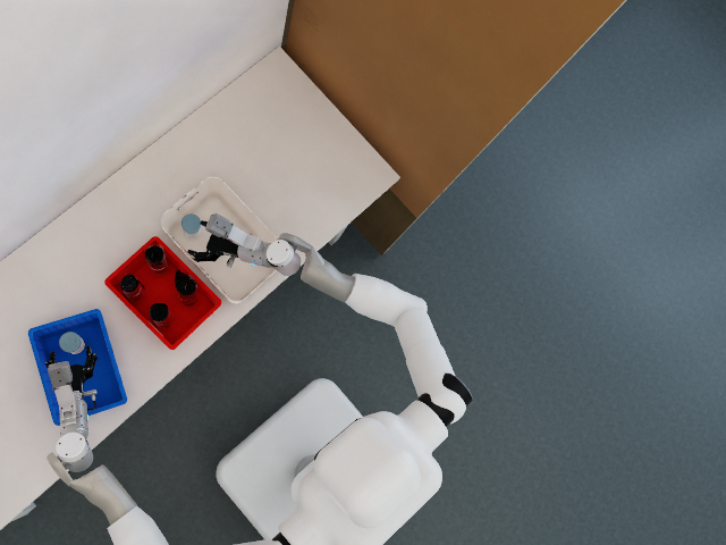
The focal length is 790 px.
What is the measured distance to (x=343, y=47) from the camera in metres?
2.007

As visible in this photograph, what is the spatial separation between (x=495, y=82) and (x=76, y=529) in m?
1.976

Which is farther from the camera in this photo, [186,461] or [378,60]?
[186,461]

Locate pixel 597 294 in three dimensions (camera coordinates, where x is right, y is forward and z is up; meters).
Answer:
(0.909, 3.072, -0.086)

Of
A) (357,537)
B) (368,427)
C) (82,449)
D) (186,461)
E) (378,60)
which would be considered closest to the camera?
(368,427)

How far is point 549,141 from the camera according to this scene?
3162 mm

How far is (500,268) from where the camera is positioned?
3021mm

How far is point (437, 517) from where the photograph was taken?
2799 millimetres

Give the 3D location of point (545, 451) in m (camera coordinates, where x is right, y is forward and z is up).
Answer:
(0.671, 2.915, -0.658)

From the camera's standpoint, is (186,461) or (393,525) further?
(186,461)

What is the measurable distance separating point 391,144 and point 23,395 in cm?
115.2

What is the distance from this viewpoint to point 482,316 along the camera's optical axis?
2.972 meters

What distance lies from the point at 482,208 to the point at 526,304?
407mm

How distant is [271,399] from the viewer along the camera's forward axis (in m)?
2.774

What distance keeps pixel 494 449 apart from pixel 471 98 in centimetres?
157.2

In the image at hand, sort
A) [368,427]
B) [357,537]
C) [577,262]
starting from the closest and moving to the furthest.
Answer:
[368,427] < [357,537] < [577,262]

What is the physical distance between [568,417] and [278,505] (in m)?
1.162

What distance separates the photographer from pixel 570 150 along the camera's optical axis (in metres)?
3.171

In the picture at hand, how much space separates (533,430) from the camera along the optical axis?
2922 mm

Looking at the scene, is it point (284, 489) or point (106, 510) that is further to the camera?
point (284, 489)

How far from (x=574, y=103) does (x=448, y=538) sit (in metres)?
1.767

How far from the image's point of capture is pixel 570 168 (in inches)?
124.22

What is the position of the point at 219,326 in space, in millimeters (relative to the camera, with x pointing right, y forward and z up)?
(-373, 2058, -140)
